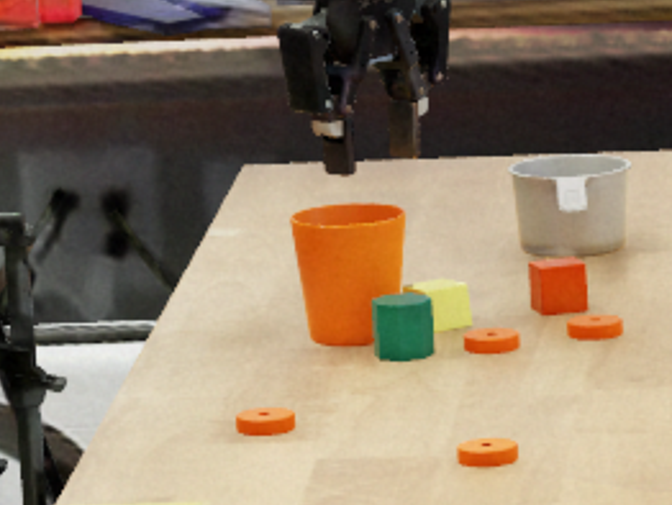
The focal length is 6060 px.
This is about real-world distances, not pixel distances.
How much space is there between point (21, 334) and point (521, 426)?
0.488 m

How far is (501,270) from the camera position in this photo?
421.3 cm

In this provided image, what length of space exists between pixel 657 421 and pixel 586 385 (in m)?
0.117

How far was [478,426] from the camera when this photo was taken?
374.8 centimetres

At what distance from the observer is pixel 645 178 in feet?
14.825

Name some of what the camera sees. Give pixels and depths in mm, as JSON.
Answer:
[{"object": "gray cup", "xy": [593, 196], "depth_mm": 4228}, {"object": "orange cup", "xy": [337, 242], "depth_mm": 3969}, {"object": "green octagonal block", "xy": [398, 316], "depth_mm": 3934}, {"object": "red block", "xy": [555, 285], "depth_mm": 4054}]

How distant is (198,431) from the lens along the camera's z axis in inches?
148.60

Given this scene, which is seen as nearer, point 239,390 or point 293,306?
point 239,390

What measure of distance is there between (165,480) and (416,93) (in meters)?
0.408

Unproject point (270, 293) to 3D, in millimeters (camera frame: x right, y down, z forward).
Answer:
(-45, 28, 4177)

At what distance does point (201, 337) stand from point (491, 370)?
0.790 ft

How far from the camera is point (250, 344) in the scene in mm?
4018

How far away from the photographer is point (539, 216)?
4237mm

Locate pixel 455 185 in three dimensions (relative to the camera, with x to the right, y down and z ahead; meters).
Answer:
(0.089, -0.050, 4.528)

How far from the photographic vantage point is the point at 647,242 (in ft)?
14.051

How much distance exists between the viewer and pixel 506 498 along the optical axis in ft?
11.686

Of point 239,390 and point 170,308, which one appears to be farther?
point 170,308
